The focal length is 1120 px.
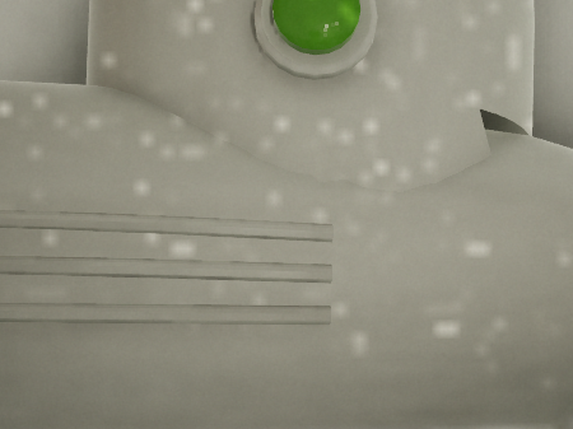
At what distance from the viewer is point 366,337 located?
0.265 ft

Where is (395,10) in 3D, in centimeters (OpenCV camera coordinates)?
(0.8, -1.6, 8.7)

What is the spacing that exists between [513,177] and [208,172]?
0.078 ft

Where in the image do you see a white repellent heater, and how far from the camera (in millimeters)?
[224,255], 80 millimeters

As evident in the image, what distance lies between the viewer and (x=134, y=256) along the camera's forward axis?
7.9 centimetres

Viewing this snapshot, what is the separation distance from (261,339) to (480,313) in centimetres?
1.6

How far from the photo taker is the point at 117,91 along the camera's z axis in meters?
0.091

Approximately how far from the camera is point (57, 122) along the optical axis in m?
0.084

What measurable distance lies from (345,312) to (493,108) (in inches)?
0.88

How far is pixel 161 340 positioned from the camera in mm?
79

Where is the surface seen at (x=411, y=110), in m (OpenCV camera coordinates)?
(0.010, -0.008, 0.086)

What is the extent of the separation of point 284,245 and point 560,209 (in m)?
0.022

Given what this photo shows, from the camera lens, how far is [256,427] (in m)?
0.082

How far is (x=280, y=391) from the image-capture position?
0.081m

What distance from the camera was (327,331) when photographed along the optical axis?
0.080 m
